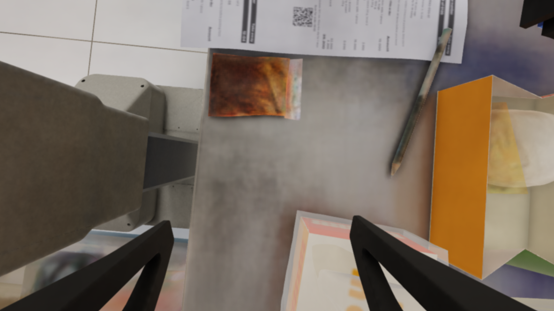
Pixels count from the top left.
How far forward, along the gripper's axis, is the brown sauce sachet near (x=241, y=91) from the tips of the jaws (centimeters)? Round it. 16
How far must I push the gripper forward so the fingertips line up with the dark pencil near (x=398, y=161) (centimeters)? Round it. 12
What's the distance to the white paper receipt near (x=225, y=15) from the camera position (centimeters)? Round it. 24
Is the white paper receipt on the gripper's right or left side? left
